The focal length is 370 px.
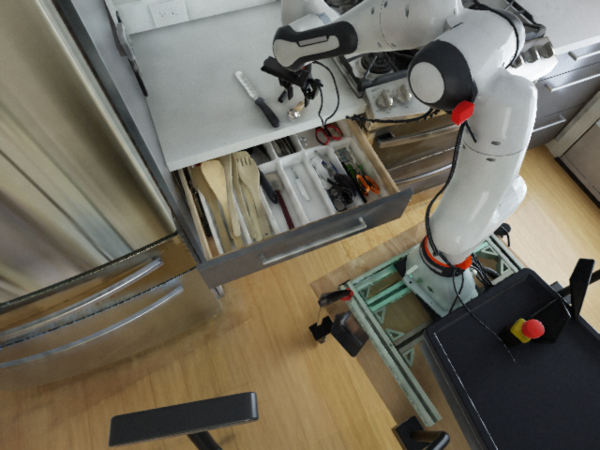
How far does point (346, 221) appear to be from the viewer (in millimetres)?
1114

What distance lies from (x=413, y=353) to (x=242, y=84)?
1003mm

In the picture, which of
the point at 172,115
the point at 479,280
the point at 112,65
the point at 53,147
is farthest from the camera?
the point at 172,115

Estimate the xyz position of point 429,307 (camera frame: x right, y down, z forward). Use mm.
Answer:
(365, 233, 1049)

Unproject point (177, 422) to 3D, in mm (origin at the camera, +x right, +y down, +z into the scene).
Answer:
(-142, 229, 434)

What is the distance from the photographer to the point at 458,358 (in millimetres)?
858

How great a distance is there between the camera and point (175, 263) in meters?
1.171

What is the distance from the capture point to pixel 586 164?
2116mm

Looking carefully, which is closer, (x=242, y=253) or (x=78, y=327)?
(x=242, y=253)

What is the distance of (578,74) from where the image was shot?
1.695 meters

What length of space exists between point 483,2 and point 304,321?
5.217 ft

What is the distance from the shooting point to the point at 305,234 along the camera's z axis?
1.077 meters

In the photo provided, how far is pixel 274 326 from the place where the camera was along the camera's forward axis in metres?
1.786

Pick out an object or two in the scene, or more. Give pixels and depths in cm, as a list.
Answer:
- wooden spoon (233, 172): 120.8 cm
- cutlery tray (287, 197): 123.9 cm
- open drawer (388, 210): 117.1 cm

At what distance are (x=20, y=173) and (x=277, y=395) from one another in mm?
1361

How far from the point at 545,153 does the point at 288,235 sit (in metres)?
2.028

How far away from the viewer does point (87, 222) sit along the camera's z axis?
0.825 meters

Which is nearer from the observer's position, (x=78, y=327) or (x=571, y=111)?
(x=78, y=327)
